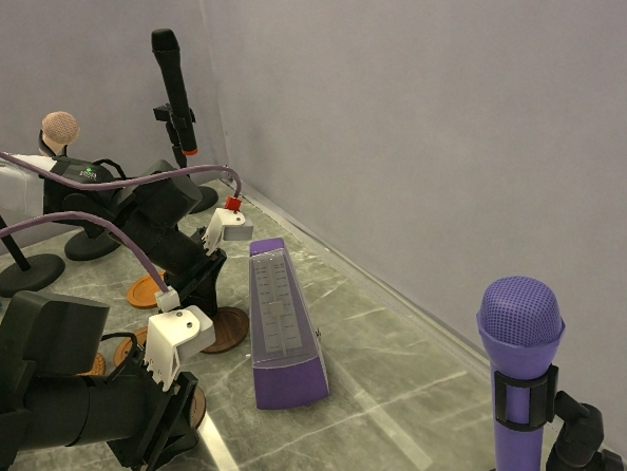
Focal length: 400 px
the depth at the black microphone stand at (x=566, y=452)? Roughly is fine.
11 inches
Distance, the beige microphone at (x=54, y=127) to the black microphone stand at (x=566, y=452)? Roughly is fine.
28 inches
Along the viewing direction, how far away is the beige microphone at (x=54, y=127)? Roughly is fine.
23 inches
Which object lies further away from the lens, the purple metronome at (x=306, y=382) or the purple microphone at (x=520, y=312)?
The purple metronome
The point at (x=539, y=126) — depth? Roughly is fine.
15 inches
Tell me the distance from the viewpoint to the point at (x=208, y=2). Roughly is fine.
34 inches
